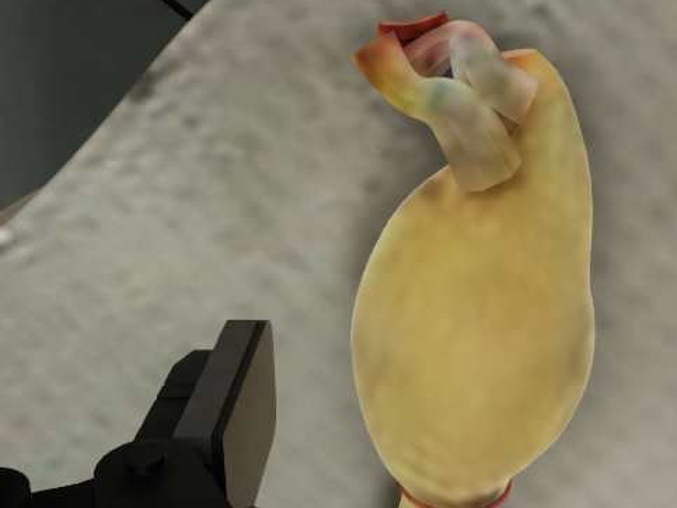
<question>Between pixel 438,212 and pixel 485,69, which lies closer to the gripper fingers? Answer in a sentence.</question>
<answer>Pixel 438,212, it's closer.</answer>
<question>In the approach direction, what's the distance between the fingertips and pixel 391,468? Answer in a sentence.</question>
<answer>Pixel 391,468 is 8 millimetres ahead.</answer>
<question>need the TCP aimed at pixel 391,468, camera frame up or down? Tell me briefly.</question>
<answer>Down, toward pixel 391,468.</answer>
<question>Relative to where the hand is now, is pixel 391,468 left or right? Tell me briefly.</question>
<answer>From what I can see, left.</answer>
